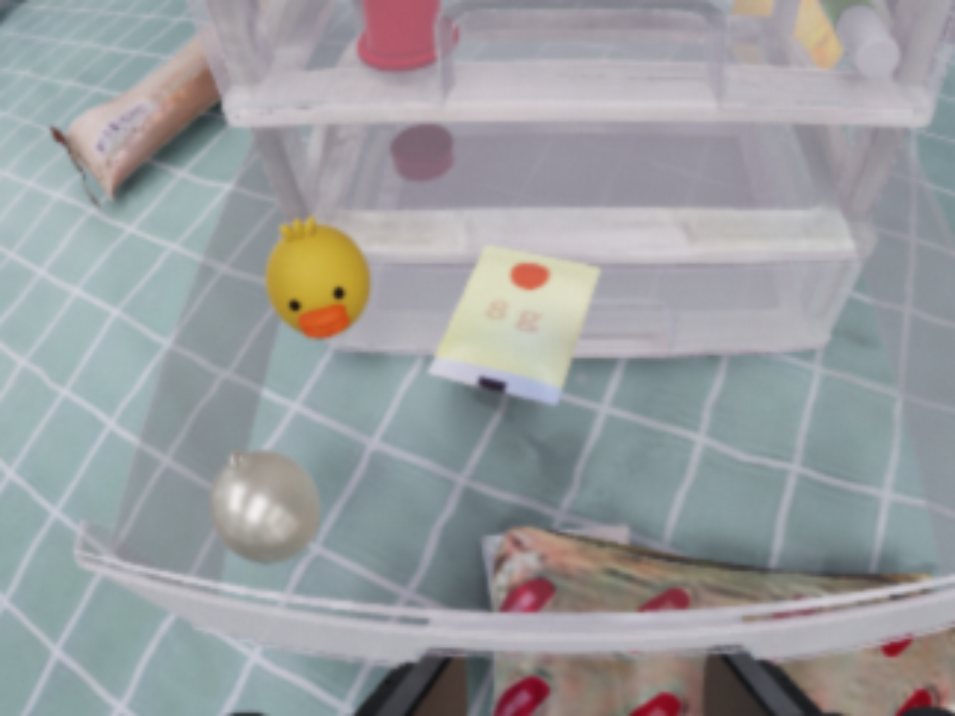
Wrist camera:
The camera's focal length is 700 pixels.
Estimate the yellow chick's real width, not how big it looks in the image. (in cm) Leave out the unit. 3.2
Measure the width of the yellow packet at column 483, row 344 from the image. (in cm) Leave out the unit. 3.7
What's the depth to the yellow packet at column 483, row 344 (cm)? Leave out the unit. 19.4
How much is the distance from the yellow packet at column 483, row 344 to the yellow chick at column 320, row 267 (cm)? Leave out the unit. 5.0
